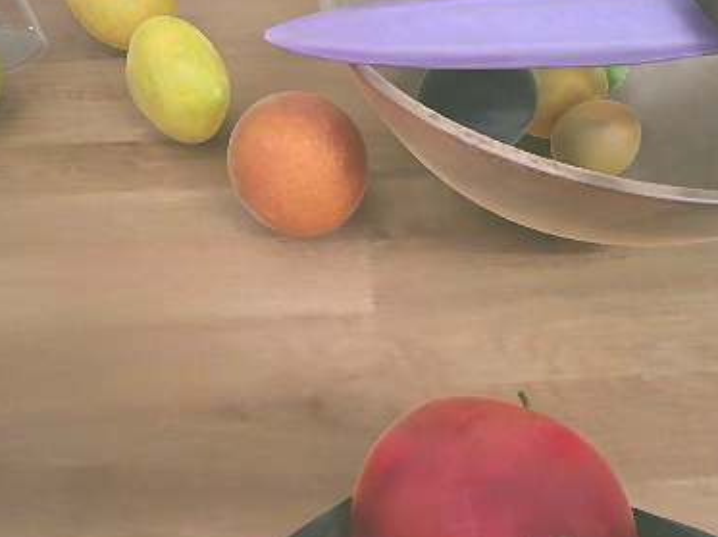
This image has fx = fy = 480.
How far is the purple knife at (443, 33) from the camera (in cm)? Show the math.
Actual size ≈ 19.6 cm
Edge pixels: (263, 41), (709, 22)
Size in the image = √((709 - 263)² + (41 - 22)²) = 446 px
Depth = focal length · actual size / size in the image = 480 · 19.6 / 446 = 21.1 cm
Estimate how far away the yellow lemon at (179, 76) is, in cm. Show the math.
Actual size ≈ 6.2 cm
Edge pixels: (143, 113), (211, 45)
Size in the image = √((211 - 143)² + (113 - 45)²) = 96 px
Depth = focal length · actual size / size in the image = 480 · 6.2 / 96 = 31.0 cm
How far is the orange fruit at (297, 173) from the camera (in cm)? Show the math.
Actual size ≈ 7.4 cm
Edge pixels: (297, 92), (297, 236)
Size in the image = 236 - 92 = 144 px
Depth = focal length · actual size / size in the image = 480 · 7.4 / 144 = 24.7 cm
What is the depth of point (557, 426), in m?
0.126
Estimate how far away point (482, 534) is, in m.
0.103
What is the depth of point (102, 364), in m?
0.247
